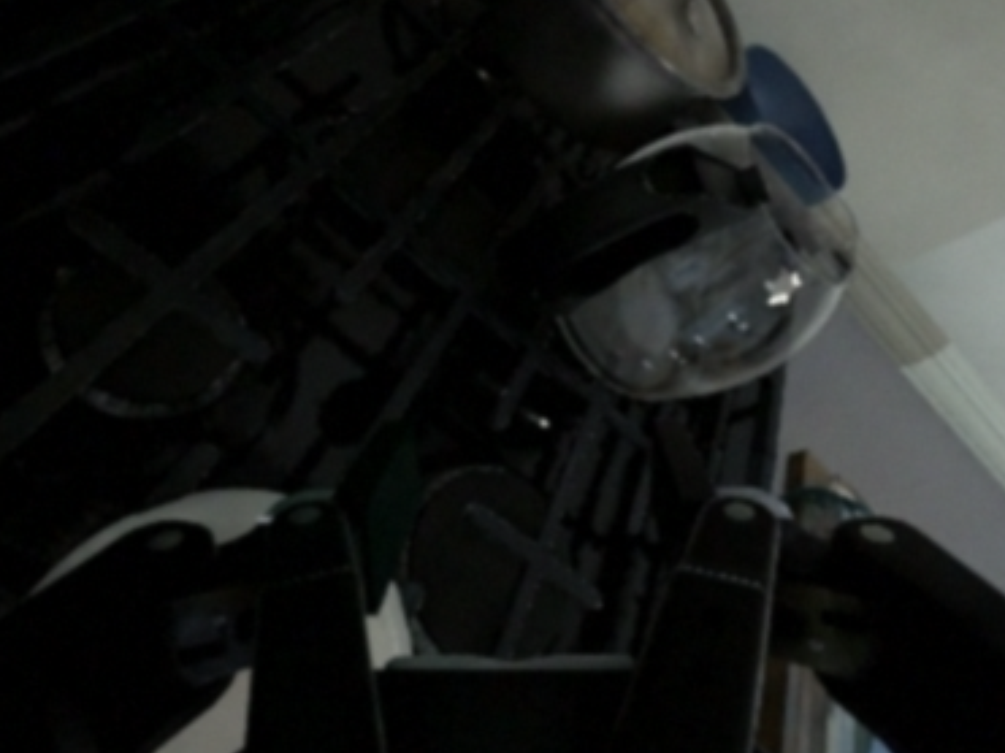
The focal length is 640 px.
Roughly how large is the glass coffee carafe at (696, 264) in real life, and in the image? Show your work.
Physical size ≈ 17.9 cm
Edges: (569, 341), (828, 186)
Size in pixels = √((828 - 569)² + (341 - 186)²) = 302 px
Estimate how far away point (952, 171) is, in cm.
74.5
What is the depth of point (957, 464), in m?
1.04
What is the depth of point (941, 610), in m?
0.08
